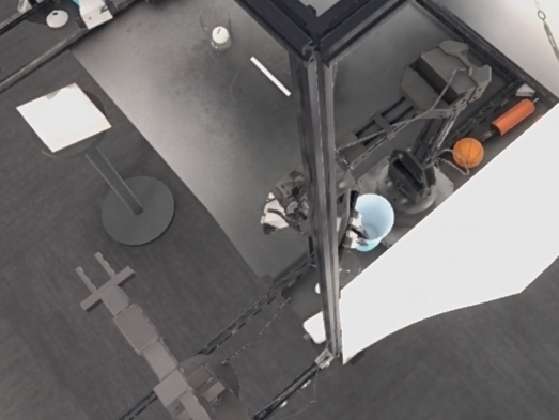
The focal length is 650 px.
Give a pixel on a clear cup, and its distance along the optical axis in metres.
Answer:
(211,19), 1.582 metres

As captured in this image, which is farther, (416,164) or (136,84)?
(136,84)

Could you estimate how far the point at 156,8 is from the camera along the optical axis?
1680 millimetres

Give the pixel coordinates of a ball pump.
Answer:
(512, 113)

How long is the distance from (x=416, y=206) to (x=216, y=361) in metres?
0.50

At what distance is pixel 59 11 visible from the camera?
1.69 meters

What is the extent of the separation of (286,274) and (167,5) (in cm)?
80.3

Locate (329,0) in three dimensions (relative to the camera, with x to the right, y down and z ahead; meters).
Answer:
(0.129, -0.536, 1.637)

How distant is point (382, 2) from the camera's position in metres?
0.35

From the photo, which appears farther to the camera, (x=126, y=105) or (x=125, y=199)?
(x=125, y=199)

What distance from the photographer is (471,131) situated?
1462 millimetres

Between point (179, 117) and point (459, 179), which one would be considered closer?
point (459, 179)

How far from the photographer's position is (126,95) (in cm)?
158.7

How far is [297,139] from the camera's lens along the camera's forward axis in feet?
4.91

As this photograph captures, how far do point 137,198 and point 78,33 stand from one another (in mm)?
756

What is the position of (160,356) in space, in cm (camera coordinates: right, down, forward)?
(-19.0, 23.5, 105.0)

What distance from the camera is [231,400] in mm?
1226

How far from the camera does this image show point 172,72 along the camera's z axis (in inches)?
62.99

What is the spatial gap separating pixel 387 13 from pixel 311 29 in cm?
4.8
